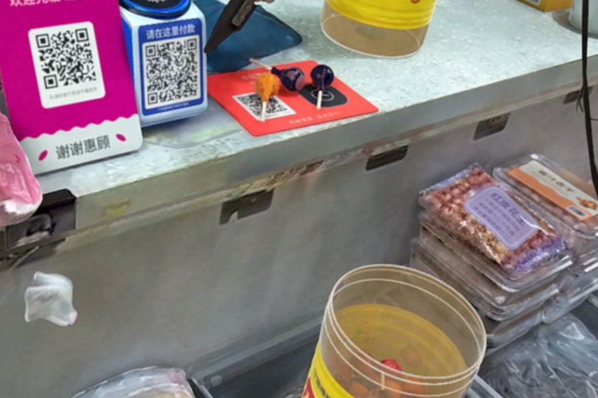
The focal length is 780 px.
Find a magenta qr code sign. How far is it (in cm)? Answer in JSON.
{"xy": [70, 117], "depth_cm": 65.2}
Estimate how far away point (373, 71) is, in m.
0.90
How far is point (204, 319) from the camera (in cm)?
84.4
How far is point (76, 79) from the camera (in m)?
0.65
